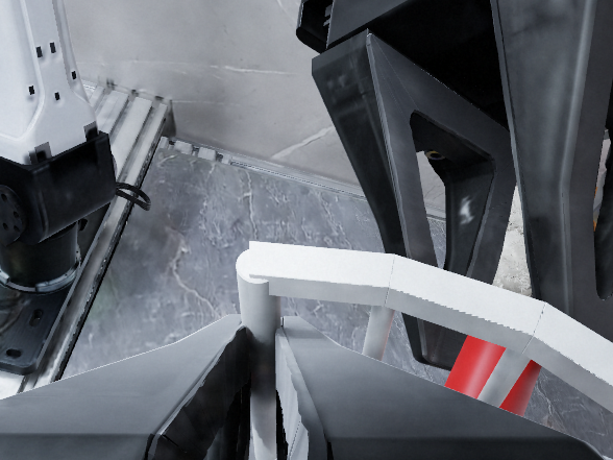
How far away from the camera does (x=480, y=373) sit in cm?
11.8

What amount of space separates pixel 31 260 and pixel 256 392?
1.356 feet

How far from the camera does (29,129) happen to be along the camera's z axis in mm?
386

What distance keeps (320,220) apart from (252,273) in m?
0.62

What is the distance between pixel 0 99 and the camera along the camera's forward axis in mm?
384

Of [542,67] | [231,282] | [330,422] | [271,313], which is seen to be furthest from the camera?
[231,282]

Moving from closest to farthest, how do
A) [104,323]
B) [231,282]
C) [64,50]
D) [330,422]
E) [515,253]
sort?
[330,422] < [64,50] < [104,323] < [231,282] < [515,253]

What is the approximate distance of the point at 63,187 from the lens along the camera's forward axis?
0.42 m

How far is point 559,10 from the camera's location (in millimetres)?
112

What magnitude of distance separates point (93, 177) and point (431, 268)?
0.39 meters

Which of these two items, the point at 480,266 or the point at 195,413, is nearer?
the point at 195,413

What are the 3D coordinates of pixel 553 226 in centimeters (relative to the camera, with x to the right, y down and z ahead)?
(4.5, 0.0, 11.6)

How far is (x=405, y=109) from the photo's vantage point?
149mm

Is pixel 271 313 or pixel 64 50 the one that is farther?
pixel 64 50

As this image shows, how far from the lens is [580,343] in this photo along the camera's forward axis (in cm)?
8.2

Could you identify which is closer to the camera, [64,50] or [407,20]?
[407,20]

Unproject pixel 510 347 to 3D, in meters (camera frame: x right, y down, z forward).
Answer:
(0.028, 0.016, 0.086)

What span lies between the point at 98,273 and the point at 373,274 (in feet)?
1.73

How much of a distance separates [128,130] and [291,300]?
0.29m

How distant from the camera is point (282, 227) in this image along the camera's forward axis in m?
0.68

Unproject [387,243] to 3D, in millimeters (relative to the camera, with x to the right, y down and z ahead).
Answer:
(19, 3, 145)

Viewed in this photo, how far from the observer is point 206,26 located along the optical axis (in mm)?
714

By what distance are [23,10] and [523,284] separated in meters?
0.54
